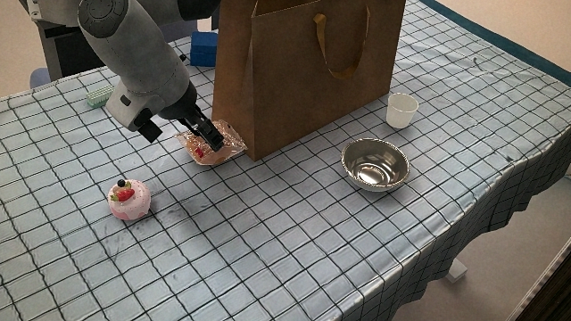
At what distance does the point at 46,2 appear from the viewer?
120.2cm

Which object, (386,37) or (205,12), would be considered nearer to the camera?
(205,12)

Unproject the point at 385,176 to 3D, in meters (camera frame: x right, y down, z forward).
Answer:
(0.191, 0.031, 1.008)

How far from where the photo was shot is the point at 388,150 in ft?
3.35

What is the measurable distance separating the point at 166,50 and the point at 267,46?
7.53 inches

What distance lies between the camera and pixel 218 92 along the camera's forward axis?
1.00 metres

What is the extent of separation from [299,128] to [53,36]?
634mm

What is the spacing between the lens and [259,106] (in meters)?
0.93

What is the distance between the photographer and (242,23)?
2.923 ft

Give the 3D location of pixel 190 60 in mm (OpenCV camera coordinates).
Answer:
(-212, -224, 1187)

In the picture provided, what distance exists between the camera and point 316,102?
103.7cm

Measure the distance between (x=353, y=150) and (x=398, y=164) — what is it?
0.09 m

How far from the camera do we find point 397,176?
39.26 inches

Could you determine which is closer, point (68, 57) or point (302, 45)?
point (302, 45)

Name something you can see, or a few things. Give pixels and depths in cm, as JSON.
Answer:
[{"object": "silver metal bowl", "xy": [368, 160], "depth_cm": 103.2}, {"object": "white cup", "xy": [403, 102], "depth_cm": 113.2}, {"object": "pink cake toy", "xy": [134, 200], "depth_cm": 85.4}]

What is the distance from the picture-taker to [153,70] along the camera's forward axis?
72.4cm

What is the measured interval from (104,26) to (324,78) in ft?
1.53

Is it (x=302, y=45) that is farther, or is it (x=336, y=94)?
(x=336, y=94)
